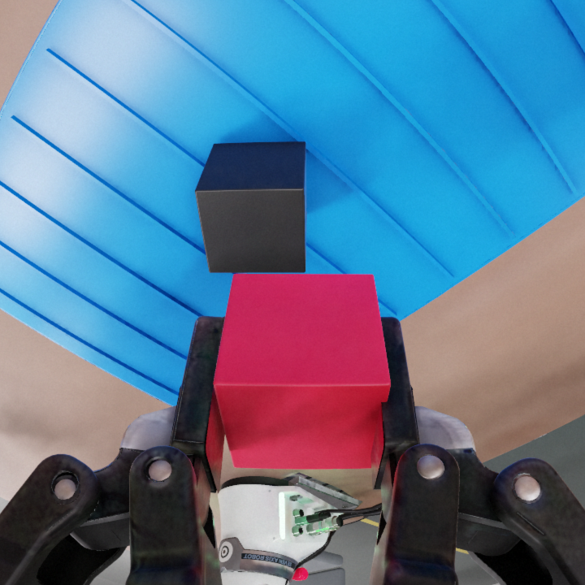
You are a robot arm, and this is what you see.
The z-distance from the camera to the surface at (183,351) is 26.3 centimetres.
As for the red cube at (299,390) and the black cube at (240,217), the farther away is the black cube.
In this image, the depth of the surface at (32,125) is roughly 16.9 centimetres.
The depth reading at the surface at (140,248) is 21.3 centimetres.
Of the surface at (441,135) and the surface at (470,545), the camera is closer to the surface at (470,545).
